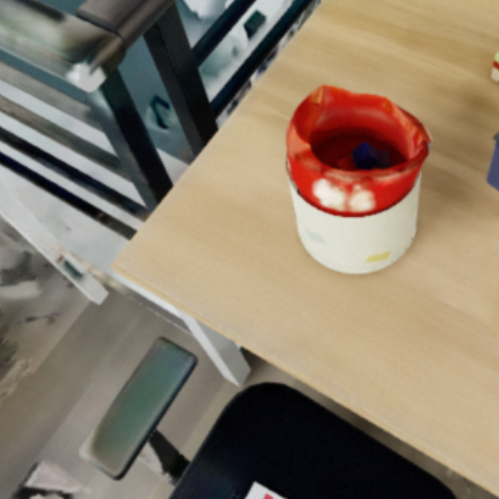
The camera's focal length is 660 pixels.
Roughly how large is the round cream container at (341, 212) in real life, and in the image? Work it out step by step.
Physical span ≈ 27.2 cm
Edges: (333, 269), (368, 93)
Span in the image = √((368 - 333)² + (269 - 93)²) = 179 px
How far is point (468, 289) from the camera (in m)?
0.989
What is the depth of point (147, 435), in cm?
99.1
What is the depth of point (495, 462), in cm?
86.1
